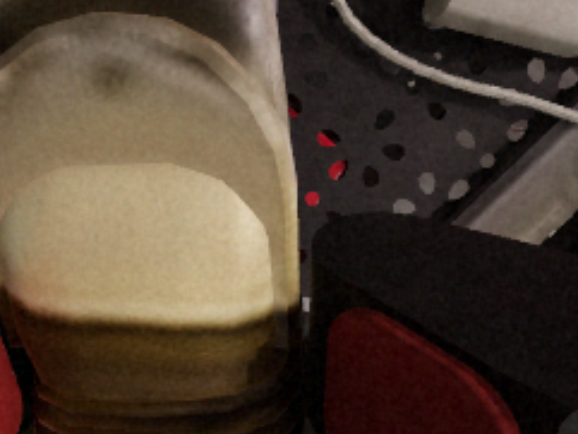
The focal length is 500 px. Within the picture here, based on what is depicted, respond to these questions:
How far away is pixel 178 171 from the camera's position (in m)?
0.068

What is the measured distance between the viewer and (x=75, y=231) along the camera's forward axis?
0.223 feet

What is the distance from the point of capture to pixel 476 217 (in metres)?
0.179

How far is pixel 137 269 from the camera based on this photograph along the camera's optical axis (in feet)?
0.225

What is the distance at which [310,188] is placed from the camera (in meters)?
0.179

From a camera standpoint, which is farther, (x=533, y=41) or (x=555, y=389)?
(x=533, y=41)

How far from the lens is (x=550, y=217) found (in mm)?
182

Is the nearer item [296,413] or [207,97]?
[207,97]

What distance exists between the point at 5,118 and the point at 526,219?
6.57 inches

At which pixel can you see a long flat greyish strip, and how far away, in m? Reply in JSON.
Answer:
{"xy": [550, 171], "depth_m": 0.178}

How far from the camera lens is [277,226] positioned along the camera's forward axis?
7.2cm

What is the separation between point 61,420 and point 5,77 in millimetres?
56

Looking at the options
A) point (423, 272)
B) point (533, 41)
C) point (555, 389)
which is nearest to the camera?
point (555, 389)

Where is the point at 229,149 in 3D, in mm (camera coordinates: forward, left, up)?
(67, 9, 9)

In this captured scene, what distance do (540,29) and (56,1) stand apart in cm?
13.7

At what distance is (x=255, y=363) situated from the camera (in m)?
0.078

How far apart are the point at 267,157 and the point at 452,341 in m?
0.033

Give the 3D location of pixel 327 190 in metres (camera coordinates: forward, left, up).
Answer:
(0.179, -0.012, 0.009)
